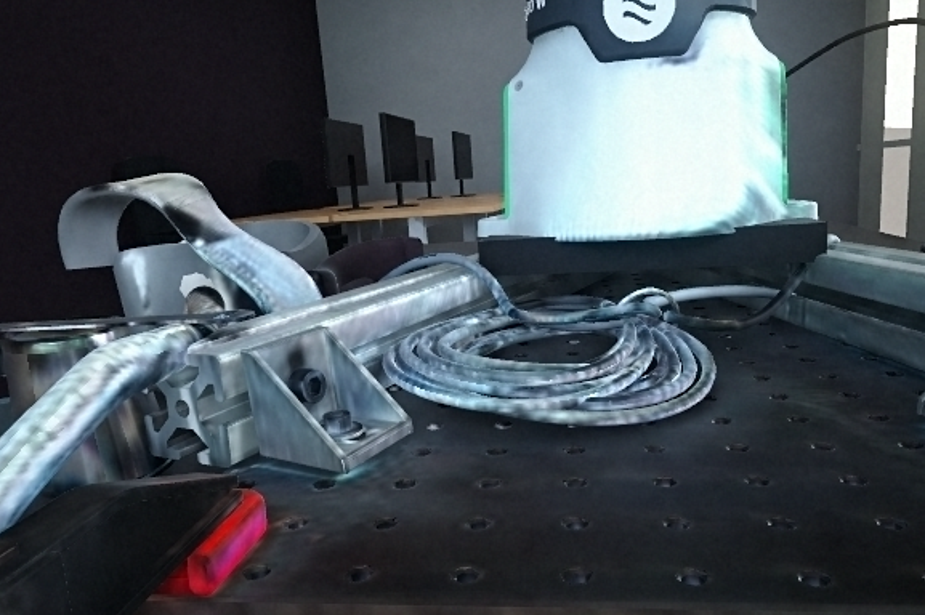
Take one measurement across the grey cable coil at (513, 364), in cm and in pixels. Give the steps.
True size ≈ 12.8 cm
Edges: (383, 359), (714, 374)
Size in the image = √((714 − 383)² + (374 − 359)²) = 331 px
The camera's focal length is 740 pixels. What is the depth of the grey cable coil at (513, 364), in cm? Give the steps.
Distance from the camera = focal length × true size ÷ size in the image = 740 × 12.8 ÷ 331 = 28.6 cm
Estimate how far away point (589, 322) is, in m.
0.341
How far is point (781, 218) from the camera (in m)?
0.389
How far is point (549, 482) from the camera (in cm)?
21.8
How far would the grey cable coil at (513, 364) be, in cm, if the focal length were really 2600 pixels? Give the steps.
Distance from the camera = focal length × true size ÷ size in the image = 2600 × 12.8 ÷ 331 = 100.5 cm
